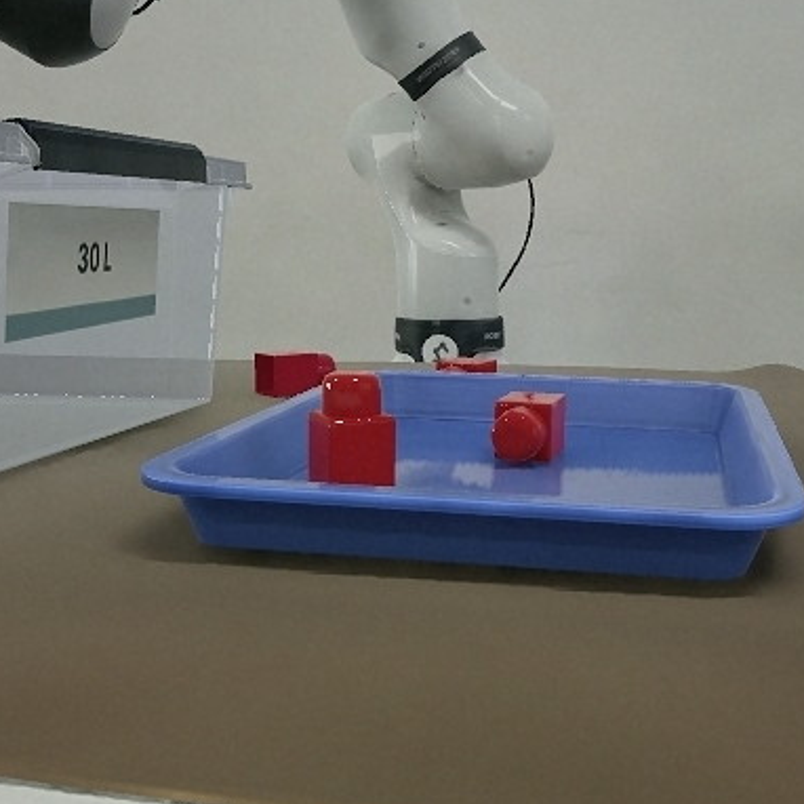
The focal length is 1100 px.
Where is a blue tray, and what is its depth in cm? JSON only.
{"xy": [615, 491], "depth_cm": 53.8}
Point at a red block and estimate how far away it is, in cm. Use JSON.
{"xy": [525, 426], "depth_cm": 57.4}
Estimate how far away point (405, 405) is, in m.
0.723
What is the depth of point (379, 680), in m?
0.318
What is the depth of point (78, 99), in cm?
177.0
